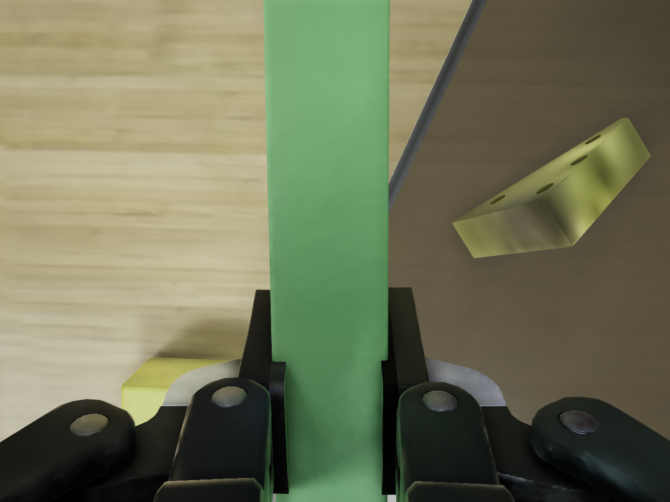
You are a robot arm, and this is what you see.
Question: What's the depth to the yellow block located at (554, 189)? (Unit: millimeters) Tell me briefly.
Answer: The yellow block located at (554, 189) lies at roughly 259 mm from the camera.

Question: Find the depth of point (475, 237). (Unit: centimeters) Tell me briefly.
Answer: Seen from the camera, point (475, 237) lies at a depth of 31.8 cm.

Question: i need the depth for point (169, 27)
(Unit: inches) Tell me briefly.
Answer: From the viewpoint of this photo, point (169, 27) is 13.1 in away.

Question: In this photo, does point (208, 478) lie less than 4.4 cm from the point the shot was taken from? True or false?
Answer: False

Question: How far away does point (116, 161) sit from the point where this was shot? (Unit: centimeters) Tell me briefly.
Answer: The camera sees point (116, 161) at a depth of 34.3 cm.

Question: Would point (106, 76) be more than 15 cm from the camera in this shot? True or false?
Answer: True

